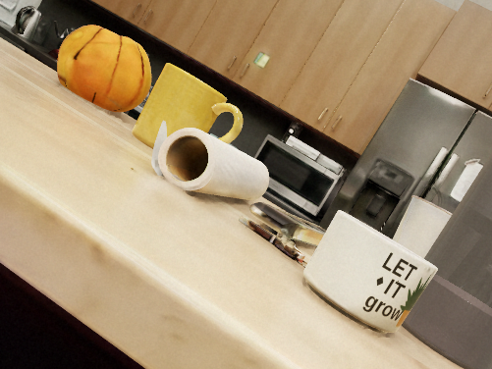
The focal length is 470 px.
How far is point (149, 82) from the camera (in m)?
0.729
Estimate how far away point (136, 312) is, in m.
0.196
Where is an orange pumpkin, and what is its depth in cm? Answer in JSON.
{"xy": [84, 73], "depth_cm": 65.9}
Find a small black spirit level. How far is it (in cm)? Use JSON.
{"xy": [275, 215], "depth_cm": 45.3}
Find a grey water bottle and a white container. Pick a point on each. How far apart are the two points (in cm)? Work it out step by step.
Grey water bottle: pixel (472, 277), depth ≈ 35.6 cm
White container: pixel (344, 281), depth ≈ 30.3 cm
Gap across the image ≈ 10.4 cm
Depth gap = 35.6 − 30.3 = 5.3 cm
Distance = √(gap across the image² + depth gap²) = √(10.4² + 5.3²) = 11.7 cm
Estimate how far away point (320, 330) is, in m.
0.246
